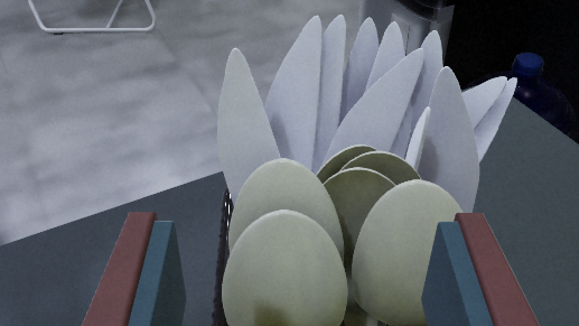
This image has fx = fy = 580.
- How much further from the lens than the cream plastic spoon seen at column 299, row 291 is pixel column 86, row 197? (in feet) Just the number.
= 5.0
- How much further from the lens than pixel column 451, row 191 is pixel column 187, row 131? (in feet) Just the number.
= 5.6
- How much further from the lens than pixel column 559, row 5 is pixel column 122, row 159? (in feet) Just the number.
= 1.2
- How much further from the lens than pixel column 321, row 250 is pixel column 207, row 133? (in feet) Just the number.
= 5.7
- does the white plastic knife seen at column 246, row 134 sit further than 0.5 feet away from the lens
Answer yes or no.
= Yes
